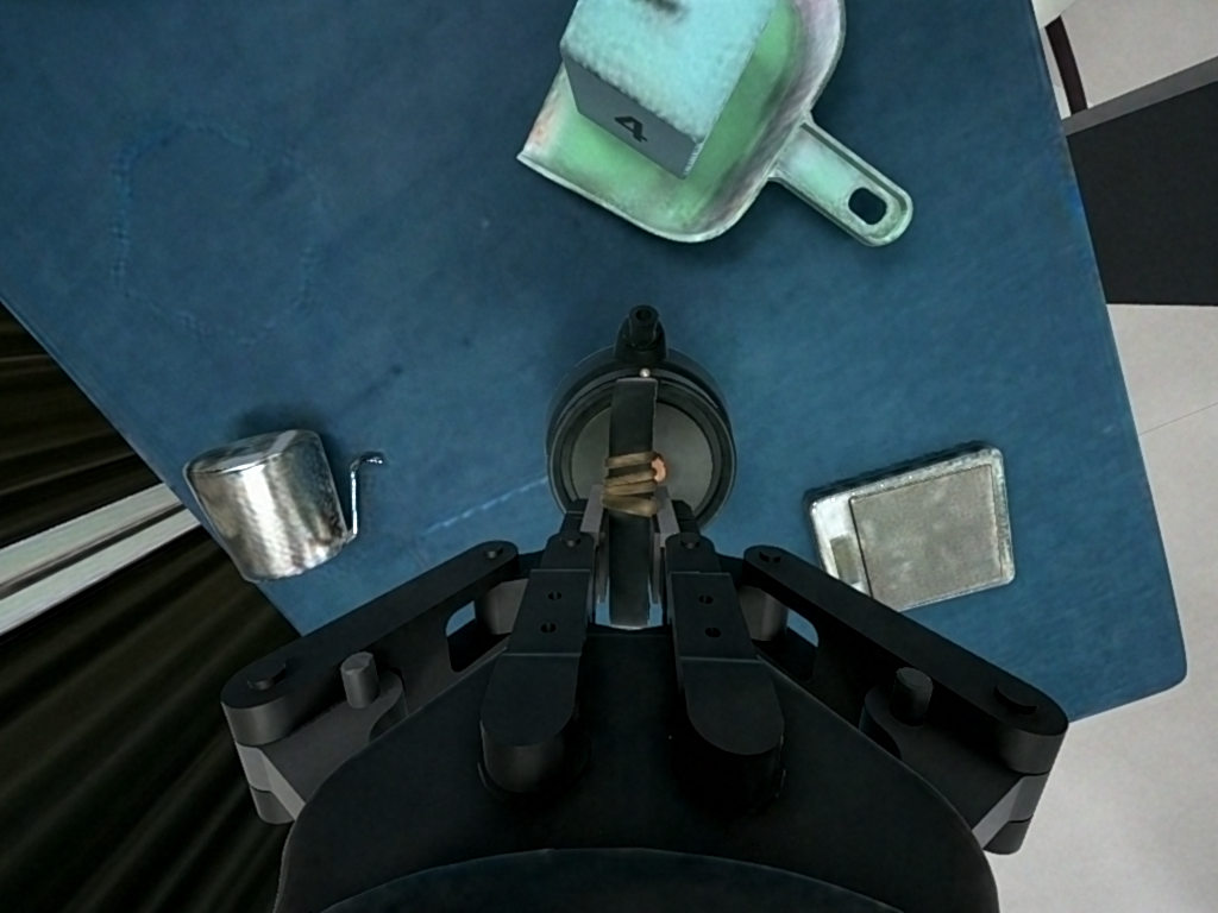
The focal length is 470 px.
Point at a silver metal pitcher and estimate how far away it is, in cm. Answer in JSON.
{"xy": [269, 528], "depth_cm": 27.8}
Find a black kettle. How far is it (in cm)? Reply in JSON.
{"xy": [597, 383], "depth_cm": 18.9}
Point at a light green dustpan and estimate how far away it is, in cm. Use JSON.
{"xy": [757, 115], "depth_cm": 25.3}
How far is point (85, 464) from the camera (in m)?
0.485
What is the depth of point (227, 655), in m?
0.493
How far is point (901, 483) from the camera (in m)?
0.305
